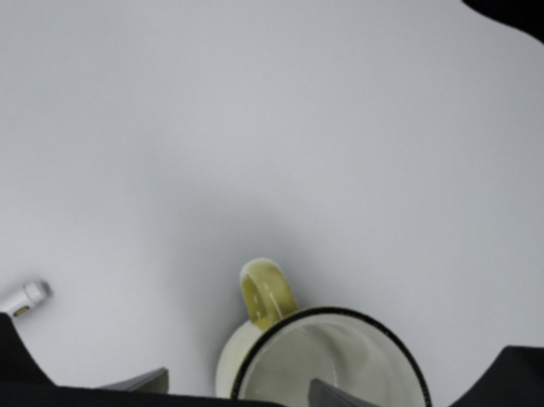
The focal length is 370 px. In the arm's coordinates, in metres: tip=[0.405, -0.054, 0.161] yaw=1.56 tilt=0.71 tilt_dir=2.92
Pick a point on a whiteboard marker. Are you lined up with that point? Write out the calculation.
Whiteboard marker: pixel (12, 301)
Going straight down, the gripper lands at: (212, 349)
Offset right in the picture ≈ -0.124 m
Offset up in the picture ≈ 0.024 m
Picture right, in the arm's axes = (cos(yaw), sin(yaw)) = (cos(1.56), sin(1.56)) = (0.011, 1.000)
Picture up, in the arm's axes = (-sin(yaw), cos(yaw)) = (-1.000, 0.011)
Move = offset right × picture right + offset up × picture up = -0.124 × (0.011, 1.000) + 0.024 × (-1.000, 0.011) = (-0.025, -0.124) m
Goal = tip + move = (0.405, -0.054) + (-0.025, -0.124) = (0.380, -0.178) m
Length of the move = √((-0.025)² + (-0.124)²) = 0.126 m
Lined up (within 0.02 m)? 0.126 ≥ 0.02, so no
